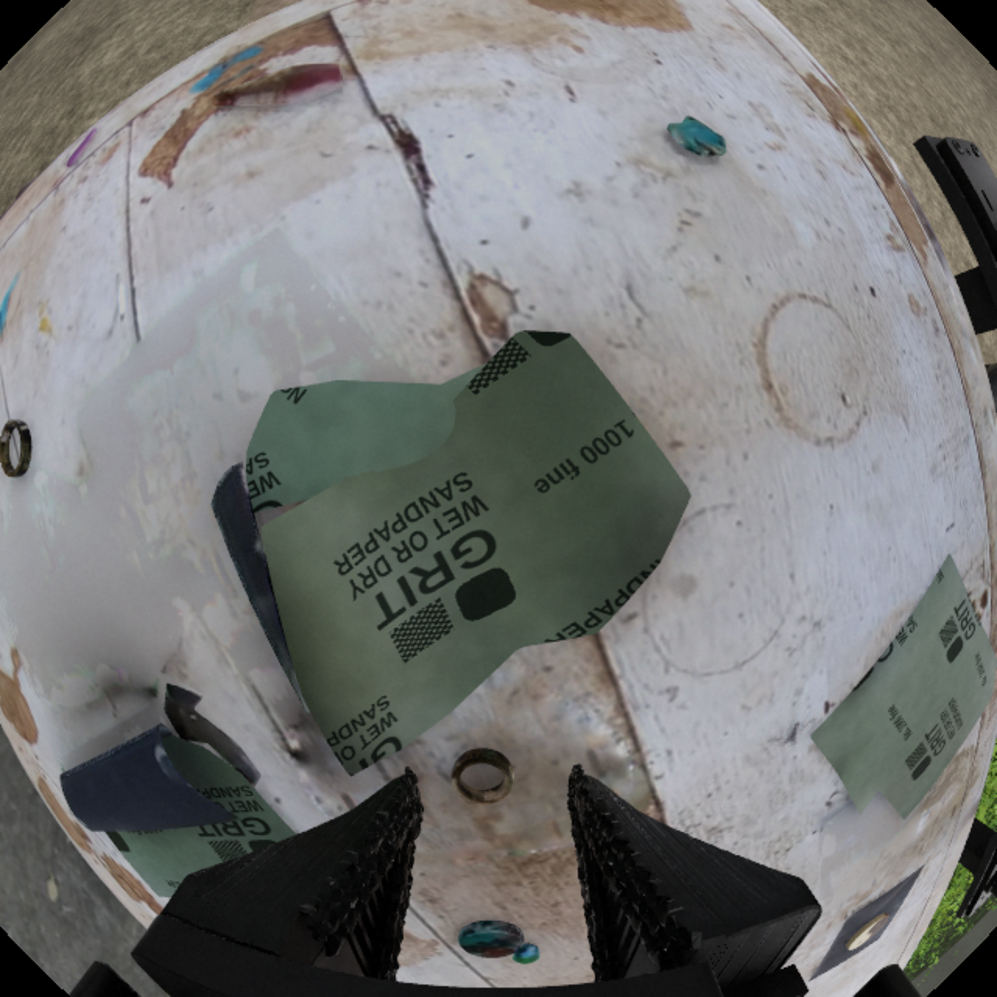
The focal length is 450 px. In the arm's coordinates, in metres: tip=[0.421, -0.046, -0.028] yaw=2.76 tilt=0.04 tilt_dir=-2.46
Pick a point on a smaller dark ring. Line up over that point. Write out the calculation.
Smaller dark ring: pixel (483, 754)
Going straight down, the gripper lands at: (495, 756)
Gap right in the picture ≈ -0.003 m
Gap up in the picture ≈ 0.001 m
Picture right, in the arm's axes = (cos(yaw), sin(yaw)) = (cos(2.76), sin(2.76)) = (-0.928, 0.372)
Picture up, in the arm's axes = (-sin(yaw), cos(yaw)) = (-0.372, -0.928)
Move = gap right × picture right + gap up × picture up = -0.003 × (-0.928, 0.372) + 0.001 × (-0.372, -0.928) = (0.002, -0.002) m
Goal = tip + move = (0.421, -0.046) + (0.002, -0.002) = (0.423, -0.048) m
Distance to move = √(0.002² + (-0.002)²) = 0.003 m
Lined up before the move (within 0.02 m)? 0.003 < 0.02, so yes
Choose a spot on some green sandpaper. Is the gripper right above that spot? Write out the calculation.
Green sandpaper: pixel (284, 465)
Going straight down, the gripper lands at: (495, 756)
Gap right in the picture ≈ -0.060 m
Gap up in the picture ≈ 0.089 m
Picture right, in the arm's axes = (cos(yaw), sin(yaw)) = (cos(2.76), sin(2.76)) = (-0.928, 0.372)
Picture up, in the arm's axes = (-sin(yaw), cos(yaw)) = (-0.372, -0.928)
Move = gap right × picture right + gap up × picture up = -0.060 × (-0.928, 0.372) + 0.089 × (-0.372, -0.928) = (0.023, -0.105) m
Goal = tip + move = (0.421, -0.046) + (0.023, -0.105) = (0.444, -0.151) m
Distance to move = √(0.023² + (-0.105)²) = 0.107 m
Lined up (within 0.02 m)? 0.107 ≥ 0.02, so no
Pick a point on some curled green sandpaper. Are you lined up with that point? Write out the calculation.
Curled green sandpaper: pixel (422, 592)
Going straight down, the gripper lands at: (495, 756)
Gap right in the picture ≈ -0.018 m
Gap up in the picture ≈ 0.054 m
Picture right, in the arm's axes = (cos(yaw), sin(yaw)) = (cos(2.76), sin(2.76)) = (-0.928, 0.372)
Picture up, in the arm's axes = (-sin(yaw), cos(yaw)) = (-0.372, -0.928)
Move = gap right × picture right + gap up × picture up = -0.018 × (-0.928, 0.372) + 0.054 × (-0.372, -0.928) = (-0.003, -0.057) m
Goal = tip + move = (0.421, -0.046) + (-0.003, -0.057) = (0.418, -0.103) m
Distance to move = √((-0.003)² + (-0.057)²) = 0.057 m
Lined up (within 0.02 m)? 0.057 ≥ 0.02, so no
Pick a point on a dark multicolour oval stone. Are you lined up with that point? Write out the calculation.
Dark multicolour oval stone: pixel (503, 935)
Going straight down, the gripper lands at: (495, 756)
Gap right in the picture ≈ 0.003 m
Gap up in the picture ≈ -0.104 m
Picture right, in the arm's axes = (cos(yaw), sin(yaw)) = (cos(2.76), sin(2.76)) = (-0.928, 0.372)
Picture up, in the arm's axes = (-sin(yaw), cos(yaw)) = (-0.372, -0.928)
Move = gap right × picture right + gap up × picture up = 0.003 × (-0.928, 0.372) + (-0.104) × (-0.372, -0.928) = (0.036, 0.098) m
Goal = tip + move = (0.421, -0.046) + (0.036, 0.098) = (0.457, 0.052) m
Distance to move = √(0.036² + 0.098²) = 0.104 m
Lined up (within 0.02 m)? 0.104 ≥ 0.02, so no
